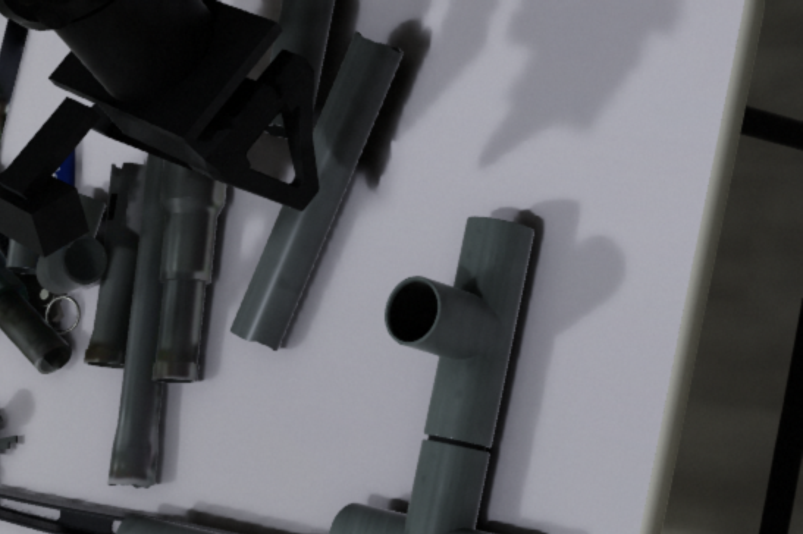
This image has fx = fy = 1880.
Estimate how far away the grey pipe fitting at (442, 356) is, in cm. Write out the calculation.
Actual size ≈ 10.1 cm
Opposite edges: (427, 434), (470, 217)
Apparent size = √((470 − 427)² + (434 − 217)²) = 221 px
Distance = focal length × actual size / apparent size = 1880 × 10.1 / 221 = 85.9 cm
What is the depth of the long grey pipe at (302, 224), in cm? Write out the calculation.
Actual size ≈ 16.2 cm
Opposite edges: (253, 341), (379, 42)
Apparent size = √((379 − 253)² + (341 − 42)²) = 324 px
Distance = focal length × actual size / apparent size = 1880 × 16.2 / 324 = 94.0 cm
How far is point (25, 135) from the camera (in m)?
1.133
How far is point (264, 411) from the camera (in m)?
0.962
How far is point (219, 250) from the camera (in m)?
1.007
